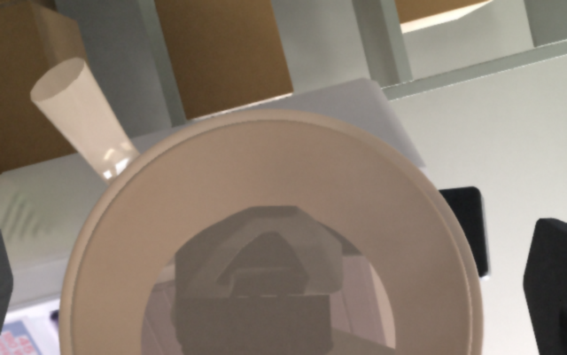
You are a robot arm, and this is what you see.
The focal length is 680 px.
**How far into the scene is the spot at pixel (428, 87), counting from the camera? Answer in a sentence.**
The spot at pixel (428, 87) lies at roughly 184 centimetres from the camera.

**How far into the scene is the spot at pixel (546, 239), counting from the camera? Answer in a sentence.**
The spot at pixel (546, 239) lies at roughly 11 centimetres from the camera.

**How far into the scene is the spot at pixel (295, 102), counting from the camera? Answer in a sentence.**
The spot at pixel (295, 102) lies at roughly 155 centimetres from the camera.

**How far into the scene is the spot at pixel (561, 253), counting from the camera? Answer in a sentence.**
The spot at pixel (561, 253) lies at roughly 10 centimetres from the camera.

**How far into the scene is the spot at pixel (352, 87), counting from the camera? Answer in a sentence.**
The spot at pixel (352, 87) lies at roughly 155 centimetres from the camera.

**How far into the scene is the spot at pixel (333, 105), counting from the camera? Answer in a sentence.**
The spot at pixel (333, 105) lies at roughly 150 centimetres from the camera.

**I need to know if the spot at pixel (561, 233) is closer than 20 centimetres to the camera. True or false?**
true

